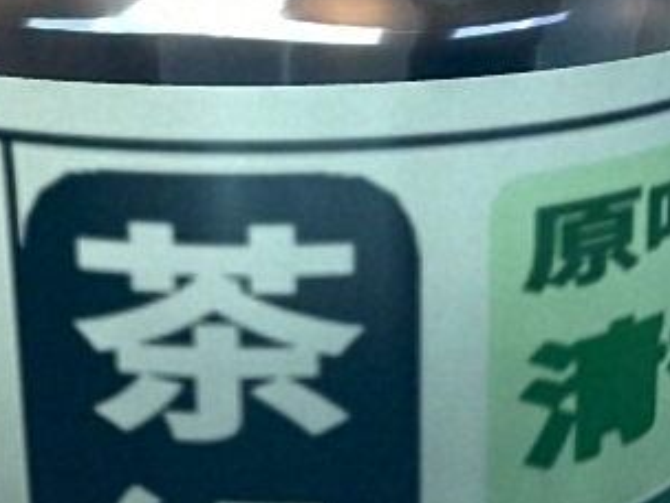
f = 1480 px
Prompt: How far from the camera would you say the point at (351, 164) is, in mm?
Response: Around 77 millimeters.

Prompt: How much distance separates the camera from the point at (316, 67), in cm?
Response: Estimated at 7.5 centimeters.

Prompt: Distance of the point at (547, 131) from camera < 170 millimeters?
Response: Yes.

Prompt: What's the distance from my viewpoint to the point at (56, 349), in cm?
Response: Somewhere near 8.2 centimeters.

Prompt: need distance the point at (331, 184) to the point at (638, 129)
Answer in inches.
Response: Somewhere around 0.7 inches.

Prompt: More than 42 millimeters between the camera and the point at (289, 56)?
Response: Yes.

